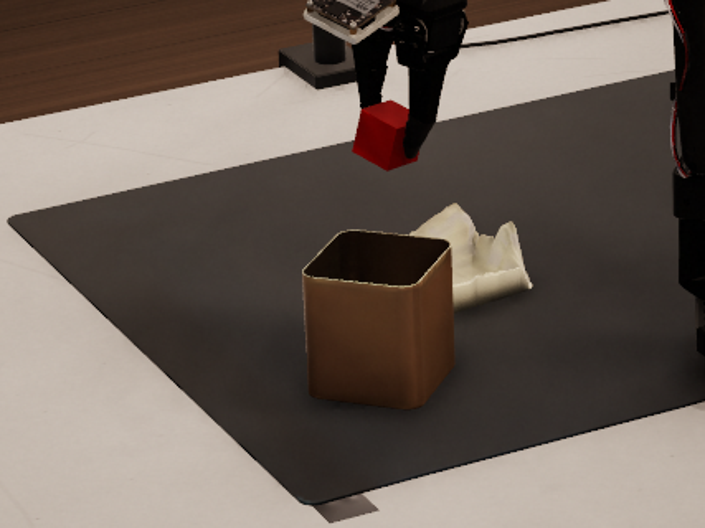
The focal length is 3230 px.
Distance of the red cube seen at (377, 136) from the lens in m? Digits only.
1.98
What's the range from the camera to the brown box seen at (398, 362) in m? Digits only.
1.92
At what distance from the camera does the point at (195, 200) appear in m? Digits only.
2.24
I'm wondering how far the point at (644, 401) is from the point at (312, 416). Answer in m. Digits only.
0.20
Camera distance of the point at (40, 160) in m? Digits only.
2.33
